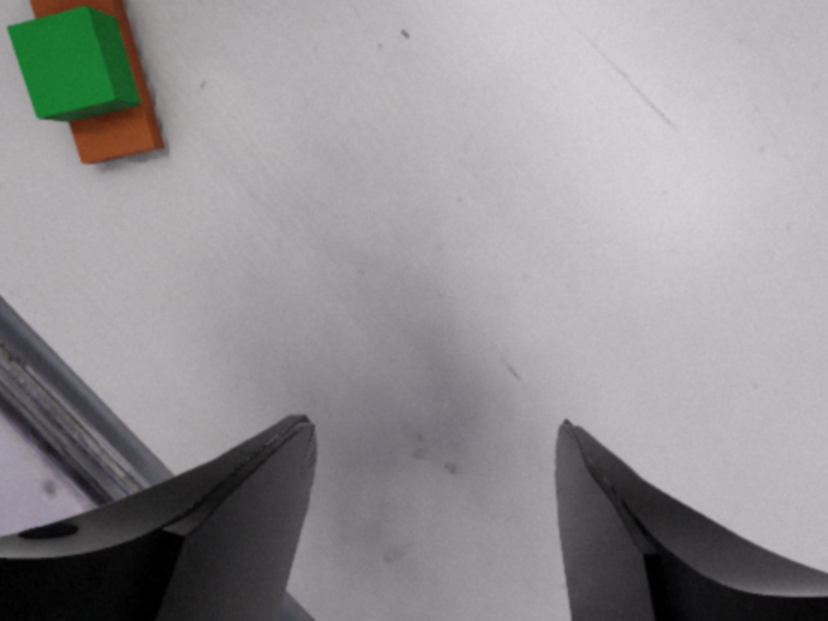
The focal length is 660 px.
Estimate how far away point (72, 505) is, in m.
0.322
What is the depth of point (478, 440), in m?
0.298
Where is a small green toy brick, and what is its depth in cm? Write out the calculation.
Position in the image: (86, 65)
Endpoints: (24, 79), (126, 51)
Apparent span = √((126 − 24)² + (79 − 51)²) = 106 px
Actual span ≈ 3.7 cm
Distance from the camera = focal length × actual span ÷ apparent span = 660 × 3.7 ÷ 106 = 23.0 cm
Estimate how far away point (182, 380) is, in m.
0.303
